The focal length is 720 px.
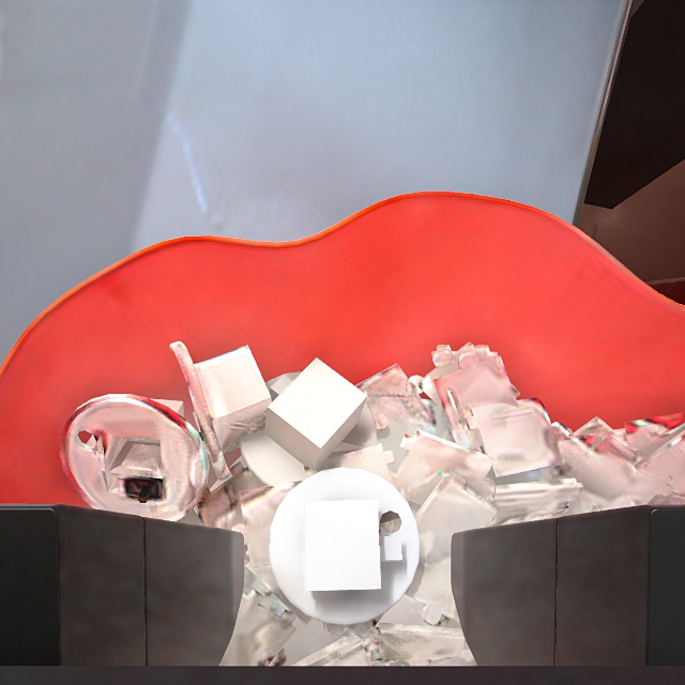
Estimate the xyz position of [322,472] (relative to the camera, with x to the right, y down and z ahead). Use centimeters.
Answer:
(-0.4, 2.9, 16.1)

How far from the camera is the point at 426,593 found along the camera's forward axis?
0.524 ft

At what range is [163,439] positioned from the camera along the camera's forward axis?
6.02 inches

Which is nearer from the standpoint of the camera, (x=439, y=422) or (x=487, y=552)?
(x=487, y=552)

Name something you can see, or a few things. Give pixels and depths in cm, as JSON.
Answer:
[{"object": "round housing", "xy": [339, 541], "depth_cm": 14.3}]

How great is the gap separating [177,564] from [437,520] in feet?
0.26

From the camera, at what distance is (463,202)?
15.3 cm

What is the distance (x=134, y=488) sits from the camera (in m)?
0.16

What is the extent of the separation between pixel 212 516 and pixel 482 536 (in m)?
0.07

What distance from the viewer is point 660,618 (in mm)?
66

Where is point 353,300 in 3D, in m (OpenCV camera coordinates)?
(0.003, -0.010, 0.163)

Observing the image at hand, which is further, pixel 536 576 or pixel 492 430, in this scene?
pixel 492 430

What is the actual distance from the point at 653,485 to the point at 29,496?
0.467 ft

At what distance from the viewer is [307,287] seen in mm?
152

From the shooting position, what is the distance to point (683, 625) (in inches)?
2.59

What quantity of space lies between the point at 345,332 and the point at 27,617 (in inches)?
4.39

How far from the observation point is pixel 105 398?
0.490ft
